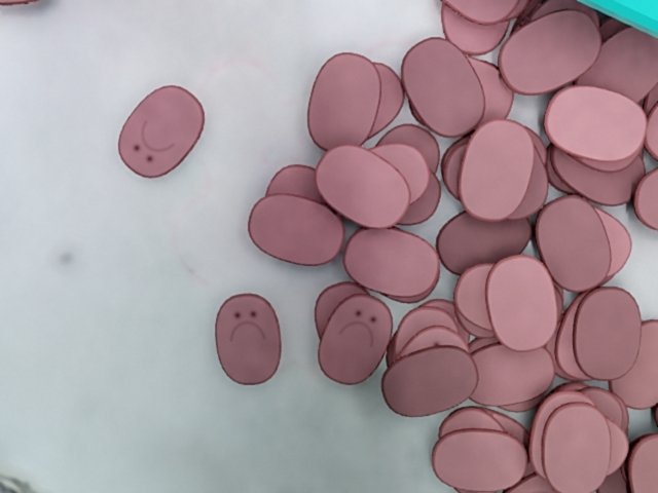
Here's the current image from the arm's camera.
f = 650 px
### what depth is the spot at pixel (633,463) at
Answer in centimetres. Answer in a sentence.
The spot at pixel (633,463) sits about 23.5 centimetres away.

### is the camera less than 10 centimetres away from the spot at pixel (462,142)
no

### The spot at pixel (650,434) is how far from the camera in centimetres? Tell me briefly.
23.5 centimetres or so.

### distance the spot at pixel (469,33) and the spot at pixel (558,82)
Answer in centimetres. Answer in a sentence.
My estimate is 3.5 centimetres.

### Depth reading at the spot at pixel (558,82) in centimetres? Tell me briefly.
Looks like 21.8 centimetres.

### In this picture, how far from the camera is the spot at pixel (469,33) in centimetres? Answer in a sentence.
It's about 22.4 centimetres away.

### Less than 10 centimetres from the camera: is that where the spot at pixel (450,450) is?
no

